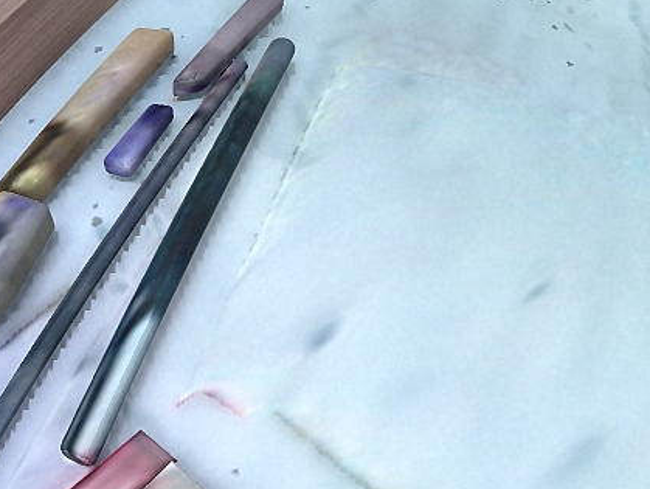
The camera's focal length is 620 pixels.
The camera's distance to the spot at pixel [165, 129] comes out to 25.4 centimeters.
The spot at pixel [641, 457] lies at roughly 21.3 centimeters from the camera.
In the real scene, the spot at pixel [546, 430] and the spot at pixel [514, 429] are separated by 1.4 centimeters, point to point.
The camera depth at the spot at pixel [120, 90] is 24.7 centimeters.
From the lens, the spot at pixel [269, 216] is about 24.3 centimeters away.
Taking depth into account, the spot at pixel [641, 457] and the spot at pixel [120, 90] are 26.2 centimeters apart.
